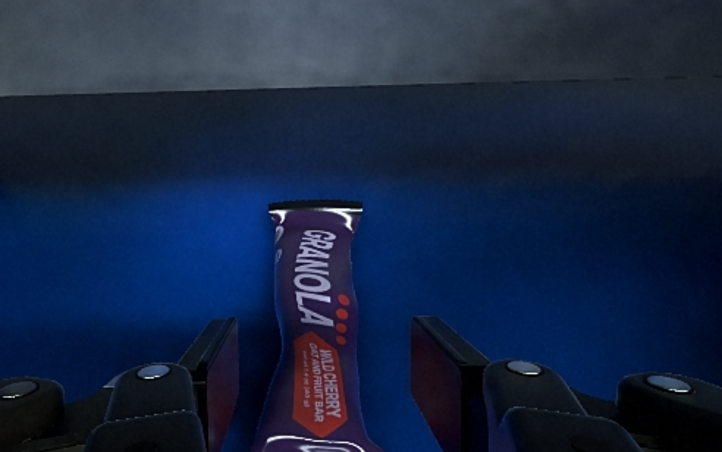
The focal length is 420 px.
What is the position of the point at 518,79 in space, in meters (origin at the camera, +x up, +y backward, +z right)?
(0.121, -0.375, 0.125)

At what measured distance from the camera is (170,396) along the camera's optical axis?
0.06 meters

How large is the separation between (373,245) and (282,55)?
18.3 cm

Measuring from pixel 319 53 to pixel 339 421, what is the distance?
272mm

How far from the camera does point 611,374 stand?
7.84 inches

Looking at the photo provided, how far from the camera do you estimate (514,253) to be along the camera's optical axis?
0.24 meters

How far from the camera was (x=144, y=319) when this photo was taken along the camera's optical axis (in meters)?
0.19

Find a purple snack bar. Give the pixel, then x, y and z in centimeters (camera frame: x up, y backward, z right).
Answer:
(326, 442), at (-7.6, -14.8, -1.4)

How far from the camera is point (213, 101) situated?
1.063 feet

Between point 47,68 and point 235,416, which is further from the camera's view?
point 47,68

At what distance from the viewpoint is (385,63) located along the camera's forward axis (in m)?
0.34

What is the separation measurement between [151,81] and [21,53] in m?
0.10

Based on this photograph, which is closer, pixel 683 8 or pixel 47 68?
pixel 47 68

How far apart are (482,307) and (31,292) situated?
225mm

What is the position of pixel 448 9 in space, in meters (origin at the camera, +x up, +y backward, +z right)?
(0.158, -0.322, 0.059)

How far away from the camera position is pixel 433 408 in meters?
0.10

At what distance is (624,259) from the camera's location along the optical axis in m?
0.25

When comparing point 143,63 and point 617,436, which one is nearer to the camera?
point 617,436
